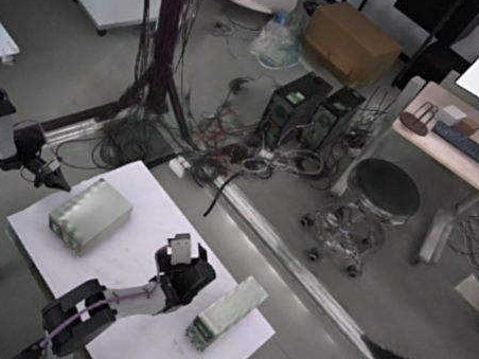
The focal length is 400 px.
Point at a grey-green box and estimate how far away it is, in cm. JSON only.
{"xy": [72, 220], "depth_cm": 122.0}
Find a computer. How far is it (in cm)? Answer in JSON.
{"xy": [287, 110], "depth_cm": 231.6}
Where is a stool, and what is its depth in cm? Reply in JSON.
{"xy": [373, 189], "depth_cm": 179.8}
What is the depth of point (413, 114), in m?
2.057
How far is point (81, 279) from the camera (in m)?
1.208
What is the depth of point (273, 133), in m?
2.480
